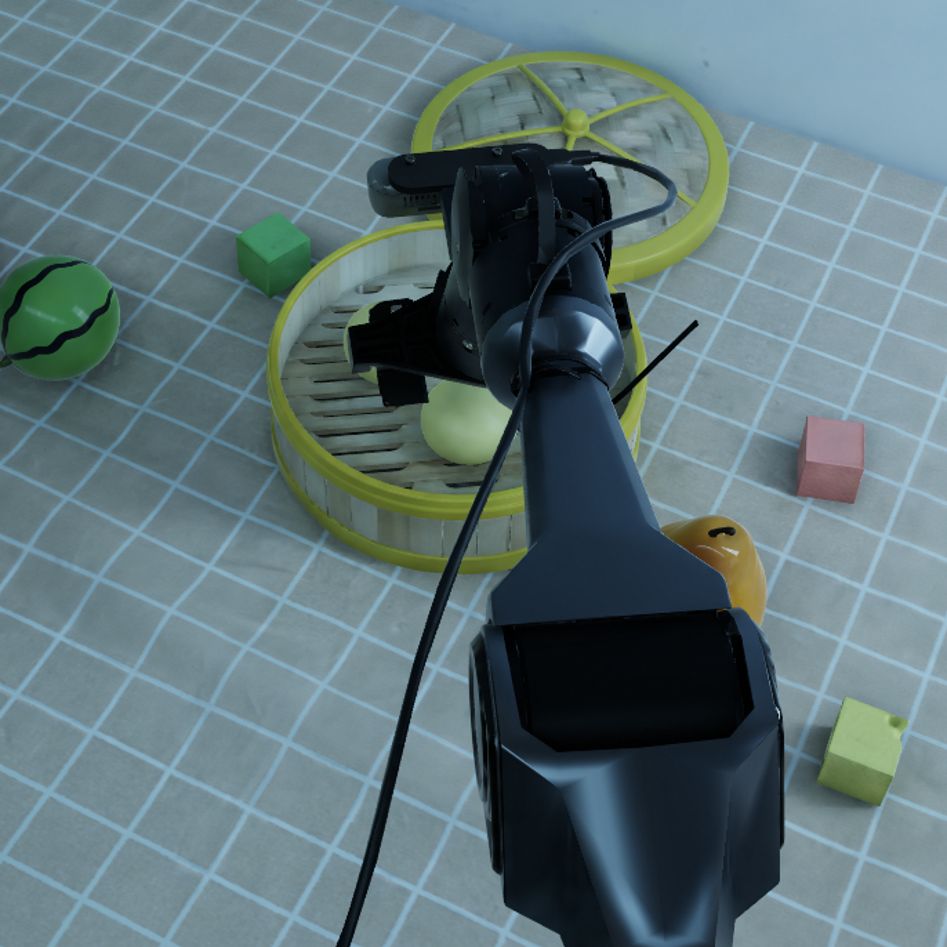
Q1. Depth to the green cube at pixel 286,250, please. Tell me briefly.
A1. Estimated at 115.6cm.

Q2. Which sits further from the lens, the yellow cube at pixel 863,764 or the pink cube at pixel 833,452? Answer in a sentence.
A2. The more distant is the pink cube.

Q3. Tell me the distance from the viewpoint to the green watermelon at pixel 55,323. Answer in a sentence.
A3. It's 106.8cm away.

